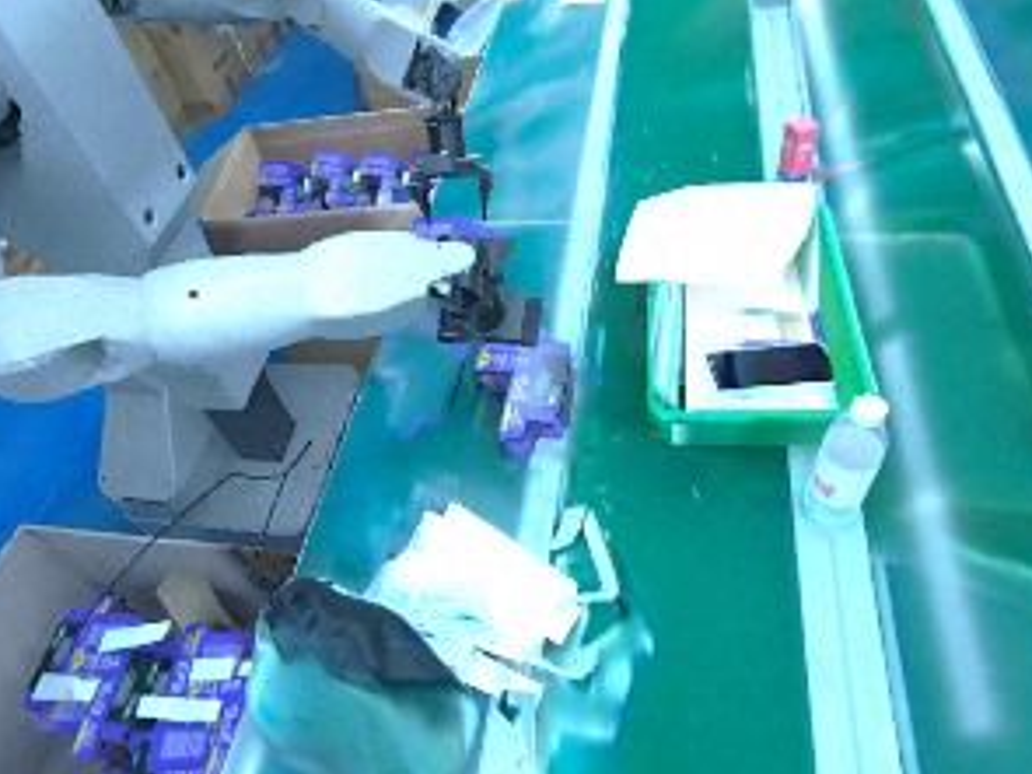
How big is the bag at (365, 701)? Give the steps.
Real size ≈ 28.0 cm
Opposite edges: (255, 643), (468, 755)
Apparent size = √((468 − 255)² + (755 − 643)²) = 241 px
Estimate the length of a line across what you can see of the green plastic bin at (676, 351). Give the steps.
Real size ≈ 28.5 cm
Opposite edges: (647, 367), (856, 312)
Apparent size = √((856 − 647)² + (367 − 312)²) = 216 px
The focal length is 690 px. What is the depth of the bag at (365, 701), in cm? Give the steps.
Depth = focal length × real size / apparent size = 690 × 28.0 / 241 = 80.2 cm
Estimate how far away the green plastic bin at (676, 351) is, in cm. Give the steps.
Depth = focal length × real size / apparent size = 690 × 28.5 / 216 = 91.0 cm
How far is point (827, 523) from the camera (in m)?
0.83
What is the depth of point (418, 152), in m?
1.88
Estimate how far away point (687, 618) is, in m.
0.81
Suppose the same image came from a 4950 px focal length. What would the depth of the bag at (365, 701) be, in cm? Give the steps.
Depth = focal length × real size / apparent size = 4950 × 28.0 / 241 = 575.1 cm
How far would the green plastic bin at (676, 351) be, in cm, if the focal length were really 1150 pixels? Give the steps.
Depth = focal length × real size / apparent size = 1150 × 28.5 / 216 = 151.7 cm
